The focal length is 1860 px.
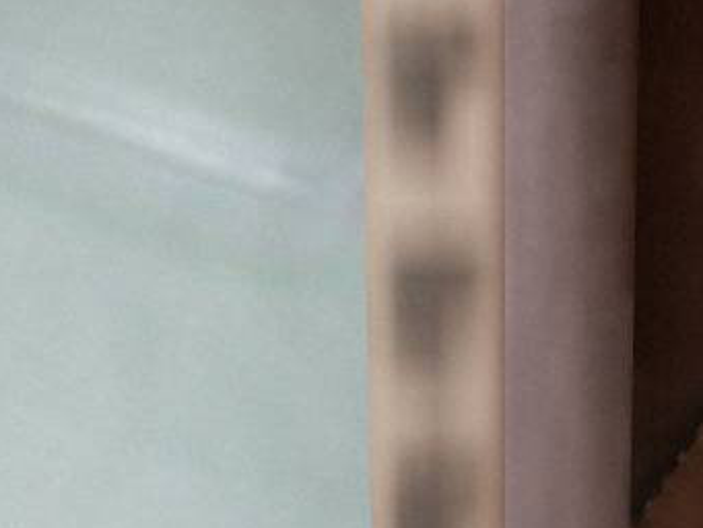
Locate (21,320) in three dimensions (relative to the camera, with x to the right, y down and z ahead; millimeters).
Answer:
(-44, 8, 256)

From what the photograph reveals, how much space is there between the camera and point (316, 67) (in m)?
0.239

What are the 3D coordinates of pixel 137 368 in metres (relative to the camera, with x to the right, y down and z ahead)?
(-0.029, 0.014, 0.254)

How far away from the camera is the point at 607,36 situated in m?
0.166

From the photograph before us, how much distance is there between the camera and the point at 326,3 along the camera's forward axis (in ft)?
0.777

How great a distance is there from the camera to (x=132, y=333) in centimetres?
25.3

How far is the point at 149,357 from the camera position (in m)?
0.253

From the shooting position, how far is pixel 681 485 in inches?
9.14

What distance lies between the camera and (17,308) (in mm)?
255

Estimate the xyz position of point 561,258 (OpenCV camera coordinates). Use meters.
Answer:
(0.014, 0.000, 0.126)

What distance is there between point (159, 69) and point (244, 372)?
0.042 m

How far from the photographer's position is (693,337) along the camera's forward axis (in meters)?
0.231

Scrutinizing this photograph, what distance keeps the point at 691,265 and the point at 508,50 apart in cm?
14.1

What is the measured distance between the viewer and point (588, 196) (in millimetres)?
149
